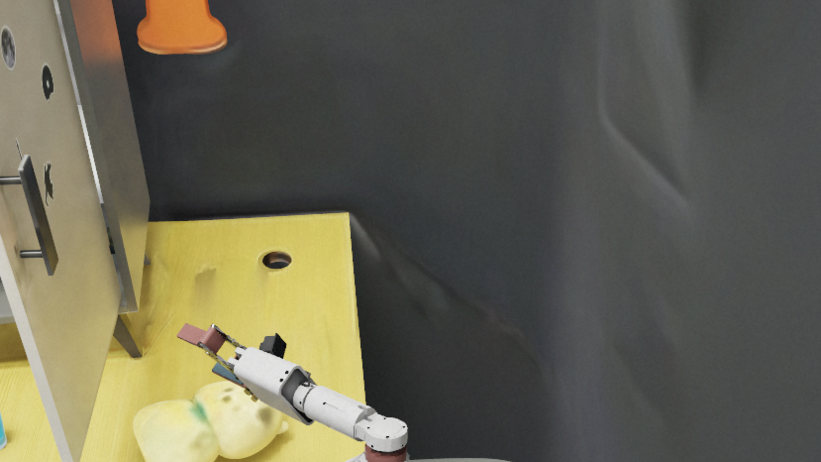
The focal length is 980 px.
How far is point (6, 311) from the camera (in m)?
1.554
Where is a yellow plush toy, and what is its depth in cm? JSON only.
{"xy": [225, 417], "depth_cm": 142.0}
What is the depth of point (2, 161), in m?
1.046
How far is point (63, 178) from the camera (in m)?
1.264
